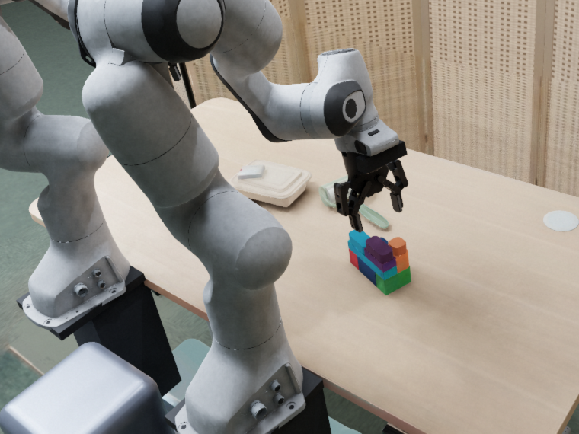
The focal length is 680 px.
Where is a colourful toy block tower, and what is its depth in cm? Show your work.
Pixel: (374, 260)
Opposite edges: (376, 236), (383, 293)
Apparent span = sqrt((383 - 376)^2 + (293 - 236)^2) = 57 px
Actual span: about 11.1 cm
Depth = focal length * actual span / apparent span = 680 * 11.1 / 57 = 132.4 cm
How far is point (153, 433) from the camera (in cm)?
118.6
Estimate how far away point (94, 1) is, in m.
0.800
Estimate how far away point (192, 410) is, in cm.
106.0
